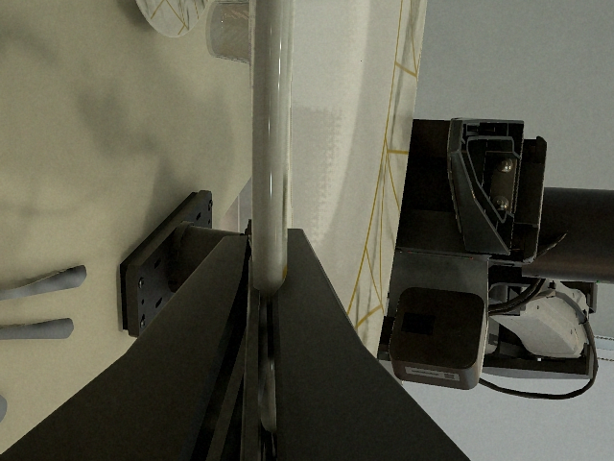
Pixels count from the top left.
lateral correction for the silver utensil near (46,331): Left.
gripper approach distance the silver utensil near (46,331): 26.4 cm.
